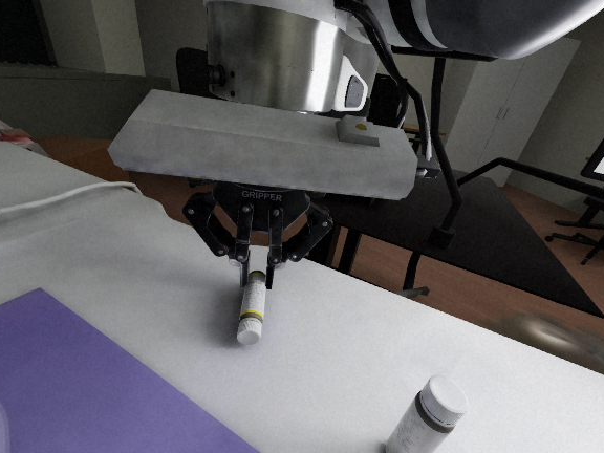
1. Guess how far the white bottle at pixel (255,278) is from the lens. (in cm)
26.7 centimetres
2. Guess how far the white cord at pixel (54,199) is from the lens. (in cm)
36.5 centimetres
3. Guess how far point (405,304) is from the lens. (in cm)
30.6 centimetres
4. Guess how far point (414,452) is from the lens. (in cm)
14.6 centimetres
5. Guess how far point (414,319) is from the lens. (in cm)
28.7 centimetres
6. Guess how far point (171,422) is from the lens. (in cm)
16.7 centimetres
